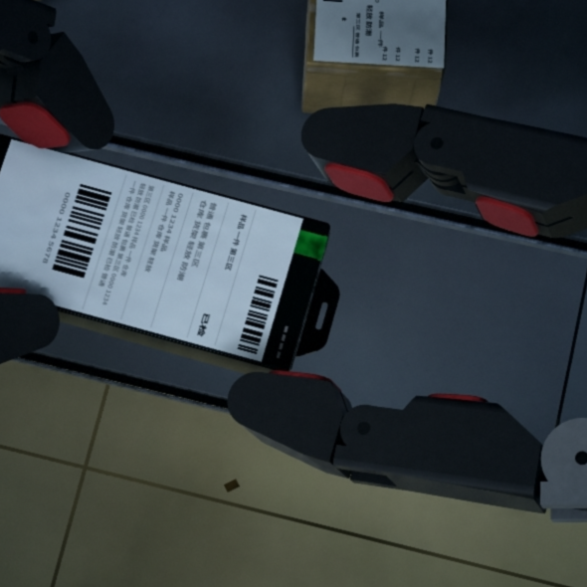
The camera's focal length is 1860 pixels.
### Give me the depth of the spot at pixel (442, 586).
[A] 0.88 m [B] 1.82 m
B

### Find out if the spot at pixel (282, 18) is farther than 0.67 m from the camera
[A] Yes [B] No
A

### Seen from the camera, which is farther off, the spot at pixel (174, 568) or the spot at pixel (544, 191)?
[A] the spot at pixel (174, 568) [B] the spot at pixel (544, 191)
A

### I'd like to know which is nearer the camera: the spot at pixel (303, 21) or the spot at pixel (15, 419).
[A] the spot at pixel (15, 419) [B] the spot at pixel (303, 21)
B

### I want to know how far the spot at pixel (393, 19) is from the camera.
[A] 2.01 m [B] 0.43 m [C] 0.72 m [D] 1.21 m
D

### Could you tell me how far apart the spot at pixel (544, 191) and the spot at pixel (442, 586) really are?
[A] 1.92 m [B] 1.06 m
B

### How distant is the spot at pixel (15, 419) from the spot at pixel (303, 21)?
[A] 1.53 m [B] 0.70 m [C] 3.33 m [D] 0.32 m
B

